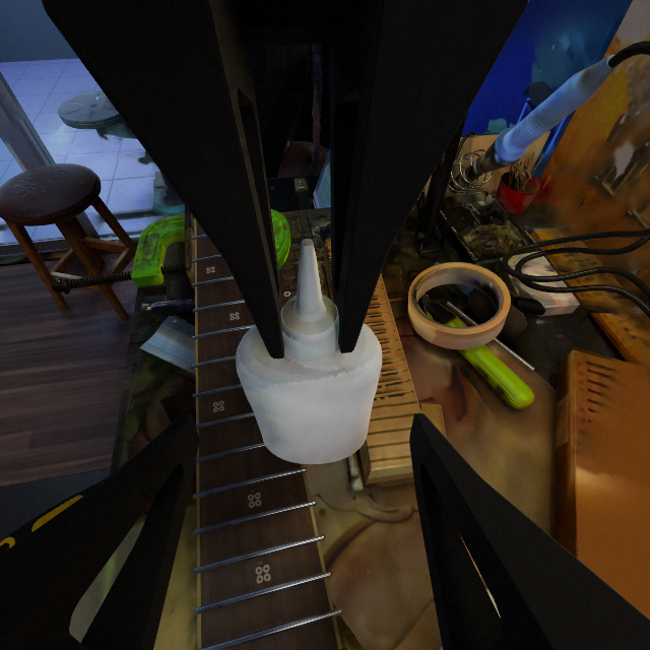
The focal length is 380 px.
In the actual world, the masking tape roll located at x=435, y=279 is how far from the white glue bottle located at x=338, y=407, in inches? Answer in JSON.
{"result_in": 12.2}
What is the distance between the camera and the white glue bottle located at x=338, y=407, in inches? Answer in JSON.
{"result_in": 4.6}
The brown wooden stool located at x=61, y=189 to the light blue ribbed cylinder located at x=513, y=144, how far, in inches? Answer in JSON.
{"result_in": 52.2}
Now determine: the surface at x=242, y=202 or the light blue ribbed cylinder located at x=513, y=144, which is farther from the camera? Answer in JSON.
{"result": "light blue ribbed cylinder located at x=513, y=144"}
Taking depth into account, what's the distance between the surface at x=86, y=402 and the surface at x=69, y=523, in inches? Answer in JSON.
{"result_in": 57.5}
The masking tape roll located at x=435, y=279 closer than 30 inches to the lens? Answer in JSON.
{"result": true}
